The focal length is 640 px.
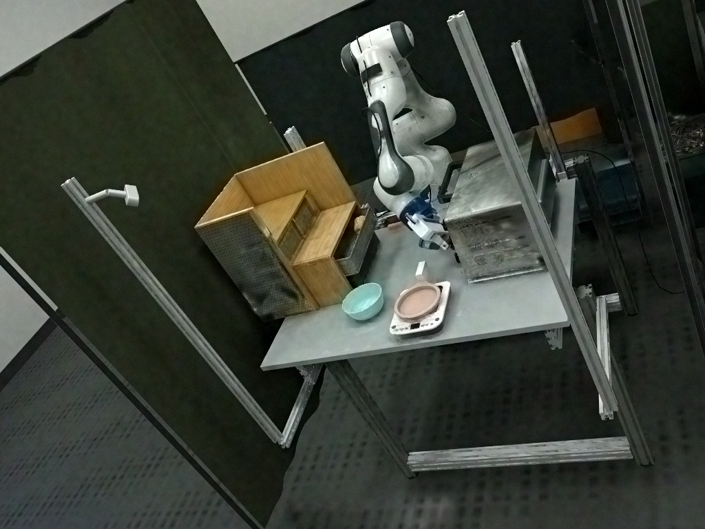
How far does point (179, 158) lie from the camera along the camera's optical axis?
2035mm

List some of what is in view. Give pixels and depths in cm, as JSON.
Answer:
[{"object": "turquoise bowl", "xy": [365, 307], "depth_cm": 187.5}, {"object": "white induction cooker", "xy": [398, 324], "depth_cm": 168.7}]

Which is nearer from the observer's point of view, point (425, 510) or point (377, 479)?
point (425, 510)

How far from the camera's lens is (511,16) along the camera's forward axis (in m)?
2.491

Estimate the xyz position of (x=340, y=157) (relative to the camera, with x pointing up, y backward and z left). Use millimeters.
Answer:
(523, -3107, 59)

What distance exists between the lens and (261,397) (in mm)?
2136

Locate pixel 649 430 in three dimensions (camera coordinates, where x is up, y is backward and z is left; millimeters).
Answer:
(-551, -2115, -988)

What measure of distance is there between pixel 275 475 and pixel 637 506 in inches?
44.73

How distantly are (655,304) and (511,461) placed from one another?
0.902 m

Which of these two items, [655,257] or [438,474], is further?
[655,257]

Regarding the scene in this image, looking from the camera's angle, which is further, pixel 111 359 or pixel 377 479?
pixel 377 479

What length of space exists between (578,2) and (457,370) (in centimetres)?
154.6

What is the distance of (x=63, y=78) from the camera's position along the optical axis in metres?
1.684

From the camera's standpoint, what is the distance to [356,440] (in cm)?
271.7

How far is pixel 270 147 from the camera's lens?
246.9cm

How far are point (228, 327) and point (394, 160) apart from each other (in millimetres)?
803

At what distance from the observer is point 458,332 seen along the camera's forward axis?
1.598m

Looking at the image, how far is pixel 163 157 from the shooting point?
1971mm
